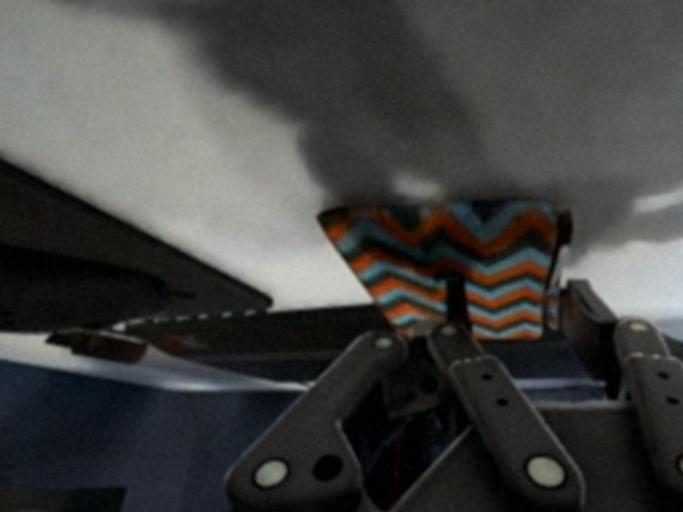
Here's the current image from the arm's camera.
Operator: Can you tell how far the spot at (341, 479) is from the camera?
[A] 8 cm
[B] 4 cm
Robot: [A] 8 cm
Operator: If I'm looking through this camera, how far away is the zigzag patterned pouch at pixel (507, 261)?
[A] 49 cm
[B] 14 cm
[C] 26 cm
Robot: [B] 14 cm
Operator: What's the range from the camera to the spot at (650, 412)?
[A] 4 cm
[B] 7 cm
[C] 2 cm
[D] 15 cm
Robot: [B] 7 cm
